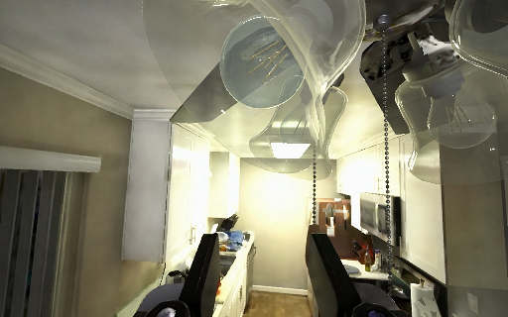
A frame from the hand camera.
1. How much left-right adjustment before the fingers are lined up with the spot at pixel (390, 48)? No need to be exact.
right: 19 cm
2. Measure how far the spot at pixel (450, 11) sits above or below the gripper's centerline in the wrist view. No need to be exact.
up: 13 cm
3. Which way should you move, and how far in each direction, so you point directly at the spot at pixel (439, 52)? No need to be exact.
right: 17 cm and up: 12 cm
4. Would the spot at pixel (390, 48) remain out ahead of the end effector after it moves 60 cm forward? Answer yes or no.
no
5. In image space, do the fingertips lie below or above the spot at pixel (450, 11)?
below
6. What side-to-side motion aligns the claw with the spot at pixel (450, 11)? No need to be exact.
right: 13 cm
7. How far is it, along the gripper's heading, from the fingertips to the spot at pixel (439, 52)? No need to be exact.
about 14 cm
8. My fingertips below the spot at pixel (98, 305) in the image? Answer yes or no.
no
